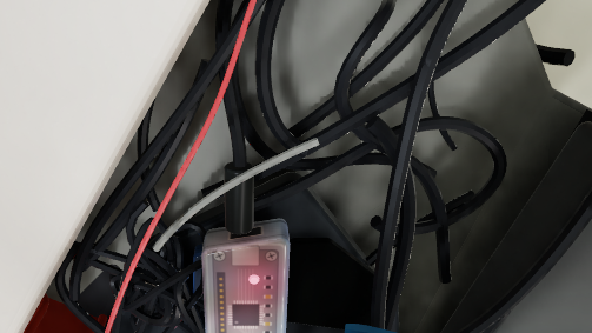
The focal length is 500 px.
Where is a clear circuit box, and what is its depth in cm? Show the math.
Location: (245, 292)
Opposite edges: (203, 299), (287, 301)
Size in the image = √((287 − 203)² + (301 − 299)²) = 84 px
Actual size ≈ 3.0 cm
Depth = focal length × actual size / size in the image = 500 × 3.0 / 84 = 17.9 cm
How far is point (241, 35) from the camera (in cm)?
11.8
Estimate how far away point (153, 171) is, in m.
0.175
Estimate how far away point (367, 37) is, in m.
0.156
